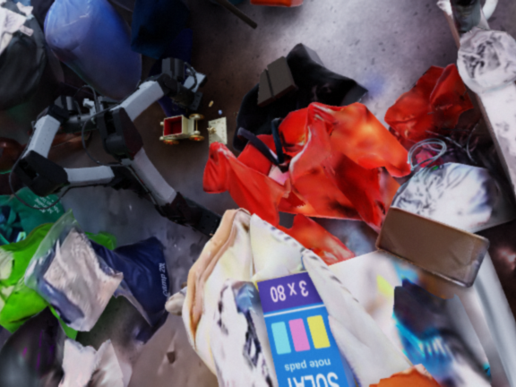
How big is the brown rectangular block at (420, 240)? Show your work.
Physical size ≈ 16.3 cm
Endpoints: (382, 225), (480, 264)
Size in the image = sqrt((480 - 382)^2 + (264 - 225)^2) = 105 px
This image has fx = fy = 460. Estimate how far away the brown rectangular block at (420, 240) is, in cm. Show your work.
Distance from the camera = focal length * physical size / size in the image = 460 * 16.3 / 105 = 71.4 cm
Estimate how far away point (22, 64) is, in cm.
156.4
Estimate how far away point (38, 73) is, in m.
1.59
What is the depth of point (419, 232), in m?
0.74
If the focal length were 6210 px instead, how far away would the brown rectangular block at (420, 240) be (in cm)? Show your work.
Distance from the camera = focal length * physical size / size in the image = 6210 * 16.3 / 105 = 964.0 cm
